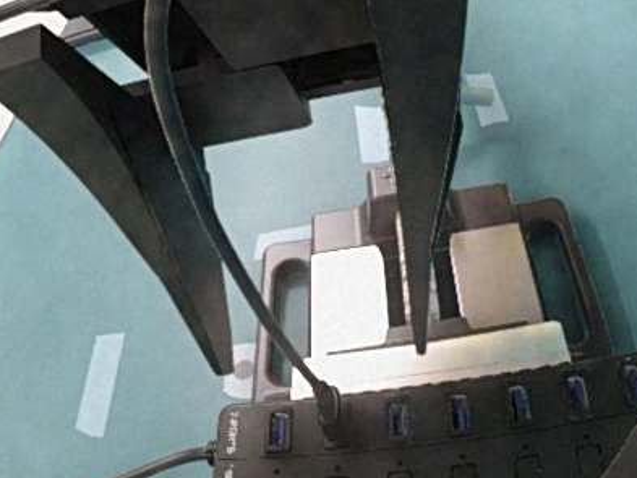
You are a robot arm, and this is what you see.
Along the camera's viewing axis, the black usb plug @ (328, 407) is 0.189 m out.
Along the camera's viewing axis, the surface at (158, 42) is 0.094 m out.
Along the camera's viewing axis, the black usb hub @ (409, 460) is 0.196 m out.
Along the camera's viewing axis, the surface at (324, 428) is 0.192 m out.
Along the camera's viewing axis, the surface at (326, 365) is 0.227 m out.
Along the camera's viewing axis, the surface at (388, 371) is 0.220 m out.
